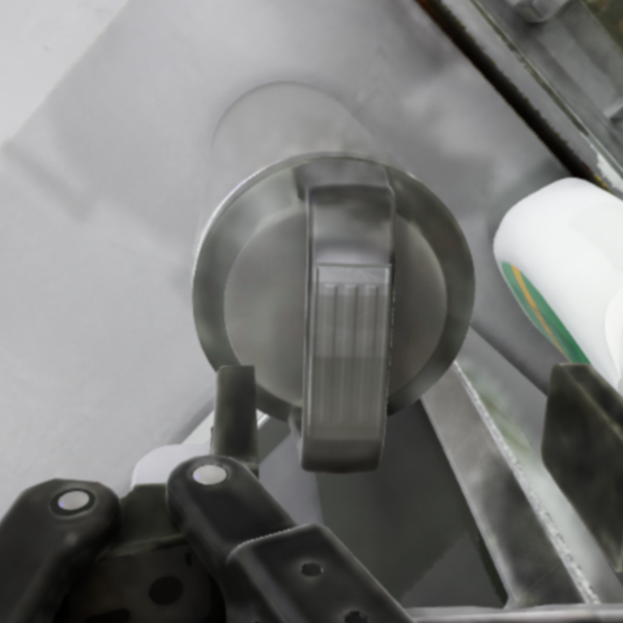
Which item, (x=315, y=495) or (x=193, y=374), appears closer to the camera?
(x=315, y=495)

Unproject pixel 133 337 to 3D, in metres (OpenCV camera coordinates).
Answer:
(-0.094, 0.014, 0.454)

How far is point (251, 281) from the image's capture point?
0.219 m

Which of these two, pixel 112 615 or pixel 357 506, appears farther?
pixel 357 506

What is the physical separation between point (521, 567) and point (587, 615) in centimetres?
9.8

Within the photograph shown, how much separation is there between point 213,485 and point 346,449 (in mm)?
88

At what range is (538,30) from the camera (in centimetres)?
33.7

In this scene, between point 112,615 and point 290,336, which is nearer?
point 112,615

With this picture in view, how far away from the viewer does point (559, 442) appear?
16.6 centimetres

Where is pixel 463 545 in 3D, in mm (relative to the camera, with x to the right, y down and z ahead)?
(38, 58, 218)

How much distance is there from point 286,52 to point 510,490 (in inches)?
10.43

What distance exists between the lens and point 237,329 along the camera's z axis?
0.731 feet

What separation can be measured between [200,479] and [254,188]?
4.43 inches

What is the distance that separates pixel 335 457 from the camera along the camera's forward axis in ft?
0.672

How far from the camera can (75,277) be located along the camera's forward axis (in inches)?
17.34

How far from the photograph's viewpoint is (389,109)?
0.425 m

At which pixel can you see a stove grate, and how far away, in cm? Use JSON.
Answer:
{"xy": [545, 13], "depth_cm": 31.8}

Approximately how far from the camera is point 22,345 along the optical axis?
451 mm
